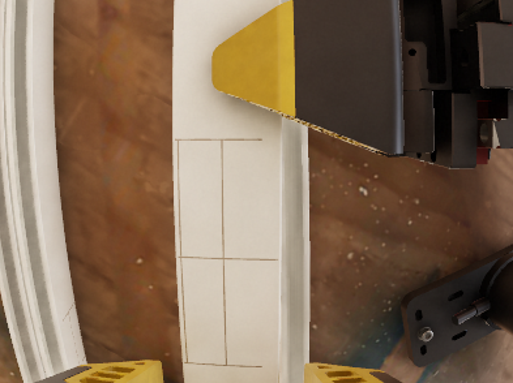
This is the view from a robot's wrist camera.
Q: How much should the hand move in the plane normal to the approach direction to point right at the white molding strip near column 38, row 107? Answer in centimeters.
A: left by 11.9; up by 11.7
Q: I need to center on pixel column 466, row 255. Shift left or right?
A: right
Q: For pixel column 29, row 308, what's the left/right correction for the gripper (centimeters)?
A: left by 13.2
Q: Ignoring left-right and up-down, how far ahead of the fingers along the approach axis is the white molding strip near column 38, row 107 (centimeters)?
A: 7.4
